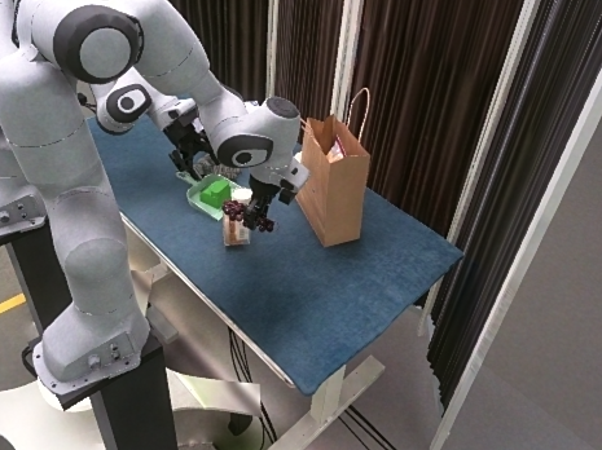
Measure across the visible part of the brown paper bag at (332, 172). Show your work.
Actual size ≈ 33.1 cm
Edge pixels: (328, 246), (336, 119)
Size in pixels = √((336 - 328)² + (246 - 119)²) = 127 px
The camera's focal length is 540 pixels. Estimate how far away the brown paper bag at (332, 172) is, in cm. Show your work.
Distance = focal length × actual size / size in pixels = 540 × 33.1 / 127 = 140.7 cm
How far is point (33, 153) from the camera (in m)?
0.763
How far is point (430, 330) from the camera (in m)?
1.938
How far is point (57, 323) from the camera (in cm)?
104.3
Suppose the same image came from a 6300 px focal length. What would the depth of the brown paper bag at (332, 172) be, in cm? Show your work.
Distance = focal length × actual size / size in pixels = 6300 × 33.1 / 127 = 1642.0 cm
